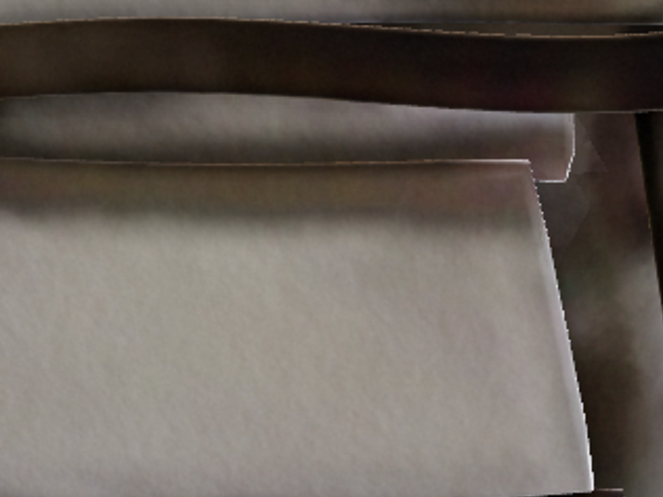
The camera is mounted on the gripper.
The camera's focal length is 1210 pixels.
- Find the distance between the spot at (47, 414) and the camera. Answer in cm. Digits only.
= 6.4
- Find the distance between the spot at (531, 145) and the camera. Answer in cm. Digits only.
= 5.7
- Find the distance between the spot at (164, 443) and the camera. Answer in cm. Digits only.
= 6.3
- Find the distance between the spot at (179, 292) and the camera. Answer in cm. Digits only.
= 6.0
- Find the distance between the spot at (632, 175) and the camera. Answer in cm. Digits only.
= 7.9
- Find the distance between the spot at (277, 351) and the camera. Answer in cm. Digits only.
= 6.1
